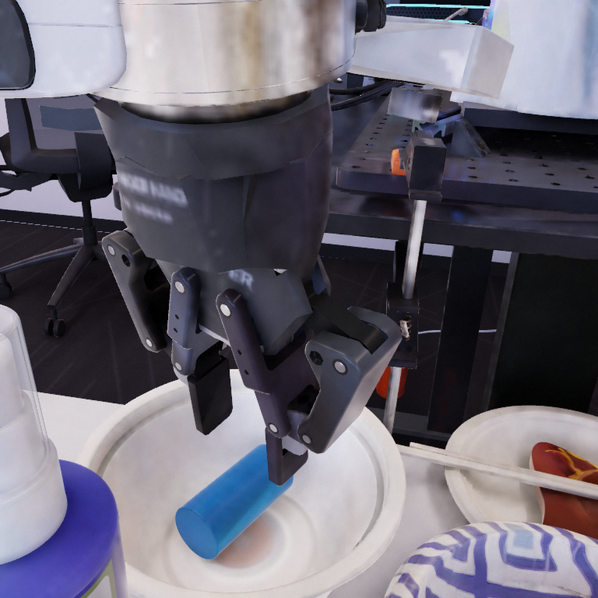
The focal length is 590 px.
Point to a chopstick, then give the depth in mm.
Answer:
[402, 449], 345 mm

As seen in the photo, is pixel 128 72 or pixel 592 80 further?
pixel 592 80

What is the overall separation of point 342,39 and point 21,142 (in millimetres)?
1825

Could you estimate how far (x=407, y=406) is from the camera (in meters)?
1.669

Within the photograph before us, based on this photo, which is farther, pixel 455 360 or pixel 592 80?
pixel 455 360

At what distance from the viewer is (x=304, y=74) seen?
153mm

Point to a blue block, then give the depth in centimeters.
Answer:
(207, 520), 27.6 centimeters

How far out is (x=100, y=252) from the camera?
2.130m

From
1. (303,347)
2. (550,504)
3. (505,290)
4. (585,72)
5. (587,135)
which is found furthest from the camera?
(587,135)

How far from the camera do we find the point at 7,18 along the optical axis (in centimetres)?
13.9

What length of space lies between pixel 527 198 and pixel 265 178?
0.248 m

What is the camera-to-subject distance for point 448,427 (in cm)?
143.7

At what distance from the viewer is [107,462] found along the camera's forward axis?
0.285 metres

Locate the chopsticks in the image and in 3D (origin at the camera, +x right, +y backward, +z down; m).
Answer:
(481, 460), at (0.105, -0.338, 0.093)

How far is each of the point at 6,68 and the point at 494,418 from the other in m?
0.338

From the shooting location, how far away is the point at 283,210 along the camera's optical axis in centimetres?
18.1

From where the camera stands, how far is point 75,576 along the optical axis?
0.424 feet

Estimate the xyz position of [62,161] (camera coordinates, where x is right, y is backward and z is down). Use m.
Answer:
(-0.723, -1.798, -0.420)

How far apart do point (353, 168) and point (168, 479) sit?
0.740 feet

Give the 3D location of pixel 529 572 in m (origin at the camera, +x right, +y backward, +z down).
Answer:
(0.107, -0.272, 0.127)
